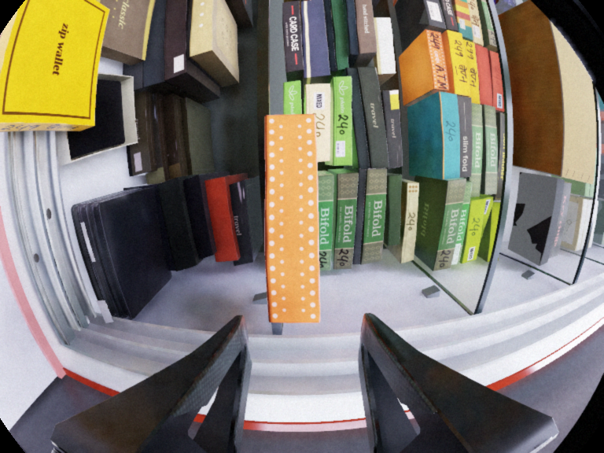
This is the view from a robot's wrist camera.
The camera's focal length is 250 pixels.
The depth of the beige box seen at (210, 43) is 218 millimetres.
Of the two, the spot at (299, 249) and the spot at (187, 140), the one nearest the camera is the spot at (299, 249).
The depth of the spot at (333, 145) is 295 millimetres.
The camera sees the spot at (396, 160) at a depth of 295 millimetres.
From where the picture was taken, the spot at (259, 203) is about 406 millimetres away.
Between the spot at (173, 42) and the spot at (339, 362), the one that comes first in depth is the spot at (339, 362).
